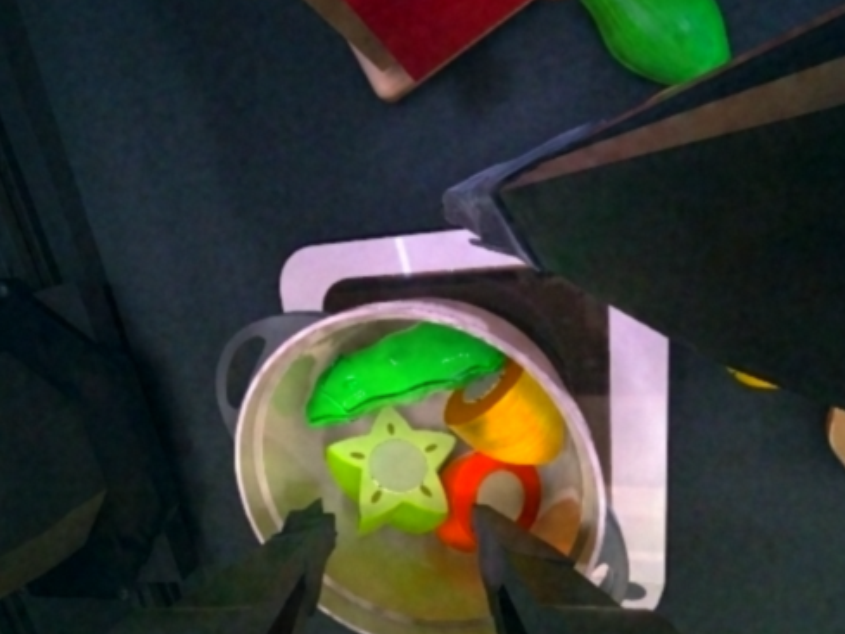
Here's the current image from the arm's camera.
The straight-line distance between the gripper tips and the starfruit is 24 millimeters.
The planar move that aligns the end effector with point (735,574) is 151 millimeters to the right and 59 millimeters down.
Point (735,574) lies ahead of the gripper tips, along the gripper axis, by 49 millimeters.
